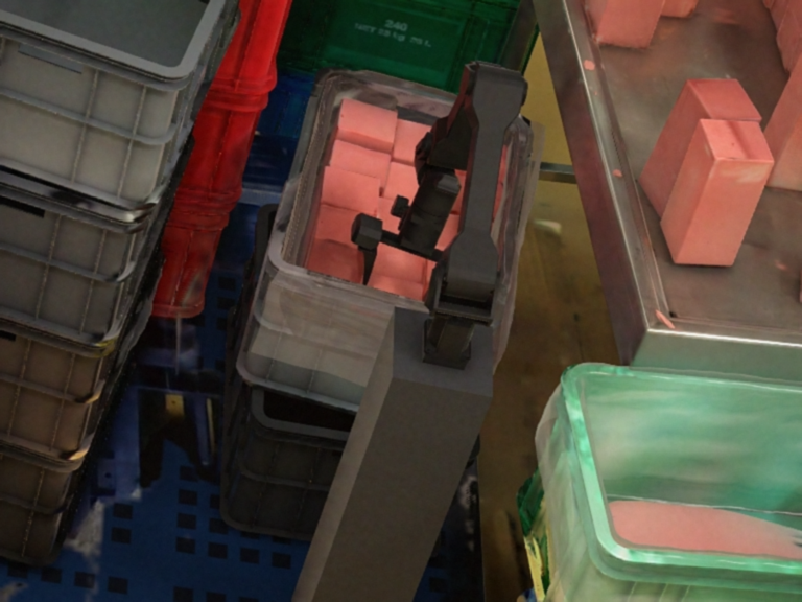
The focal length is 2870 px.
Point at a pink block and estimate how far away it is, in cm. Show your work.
Location: (696, 209)
Opposite edges: (689, 264), (744, 121)
Span in pixels = sqrt((744 - 689)**2 + (264 - 121)**2) = 153 px
Real span ~ 22.1 cm
Depth = focal length * real span / span in pixels = 2870 * 22.1 / 153 = 414.6 cm
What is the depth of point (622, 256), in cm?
408.2
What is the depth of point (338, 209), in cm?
436.1
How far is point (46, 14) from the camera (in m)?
4.045
